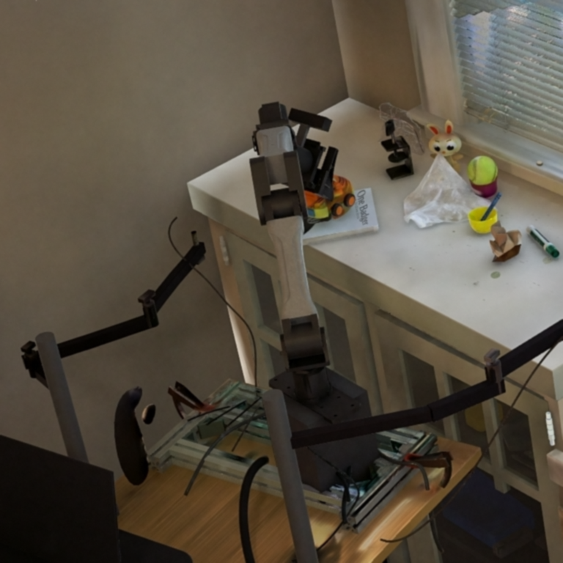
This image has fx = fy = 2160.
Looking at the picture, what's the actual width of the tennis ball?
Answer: Around 0.2 feet, I'd say.
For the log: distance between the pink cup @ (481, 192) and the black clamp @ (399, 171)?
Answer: 0.8 feet or so.
